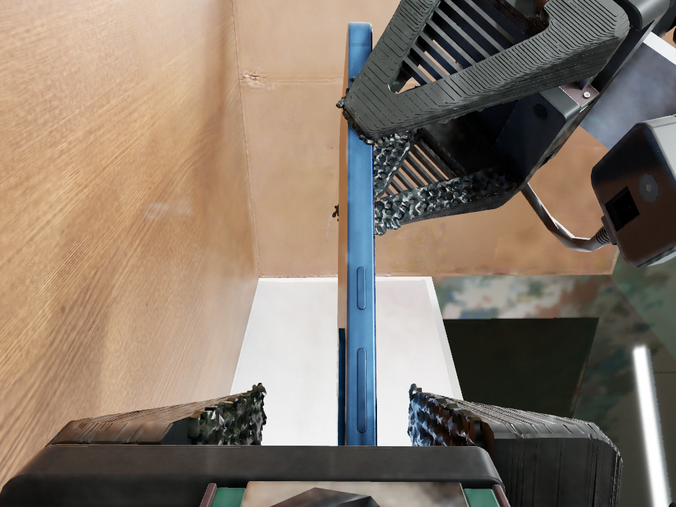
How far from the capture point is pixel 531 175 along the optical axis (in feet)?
0.806

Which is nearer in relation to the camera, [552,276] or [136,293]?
[136,293]

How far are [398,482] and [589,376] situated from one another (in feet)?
3.363

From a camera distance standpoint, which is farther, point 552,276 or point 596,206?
point 552,276

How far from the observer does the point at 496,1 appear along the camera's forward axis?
0.167 meters

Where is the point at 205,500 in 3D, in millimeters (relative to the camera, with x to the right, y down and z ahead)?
(-17, 32, 71)

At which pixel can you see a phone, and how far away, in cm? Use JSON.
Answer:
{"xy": [354, 169], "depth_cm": 15.9}

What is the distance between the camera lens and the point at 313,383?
2.923 ft

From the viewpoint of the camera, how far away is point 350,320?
0.144 m

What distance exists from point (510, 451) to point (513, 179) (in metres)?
0.180

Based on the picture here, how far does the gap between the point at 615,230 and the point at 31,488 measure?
20.0cm

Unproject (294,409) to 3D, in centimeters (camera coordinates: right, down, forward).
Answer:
(-6.7, 24.3, 84.1)

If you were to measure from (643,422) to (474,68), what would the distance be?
0.921m

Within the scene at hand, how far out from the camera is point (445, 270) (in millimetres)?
1154

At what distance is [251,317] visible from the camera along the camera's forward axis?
104.7cm

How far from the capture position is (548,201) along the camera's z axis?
3.505 feet

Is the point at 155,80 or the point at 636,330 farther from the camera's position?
the point at 636,330

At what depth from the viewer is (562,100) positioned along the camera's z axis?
20.0cm
